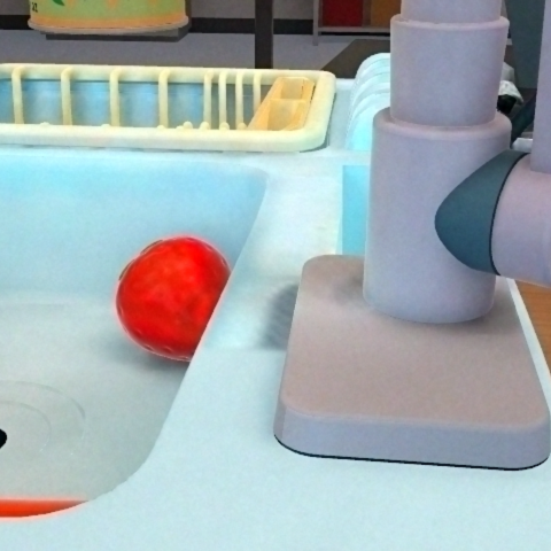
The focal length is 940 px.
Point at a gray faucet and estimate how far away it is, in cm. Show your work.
Pixel: (435, 402)
Endpoints: (285, 352), (535, 370)
Size in the image = sqrt((535 - 285)^2 + (370 - 352)^2) = 251 px
Actual size ≈ 4.7 cm
Depth = focal length * actual size / size in the image = 940 * 4.7 / 251 = 17.6 cm
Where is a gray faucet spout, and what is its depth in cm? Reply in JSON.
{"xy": [472, 233], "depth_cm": 18.1}
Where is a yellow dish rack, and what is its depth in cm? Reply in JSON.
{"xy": [280, 108], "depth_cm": 40.4}
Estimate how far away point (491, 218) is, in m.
0.178
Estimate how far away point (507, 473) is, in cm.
15.9
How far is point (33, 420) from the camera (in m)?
0.290
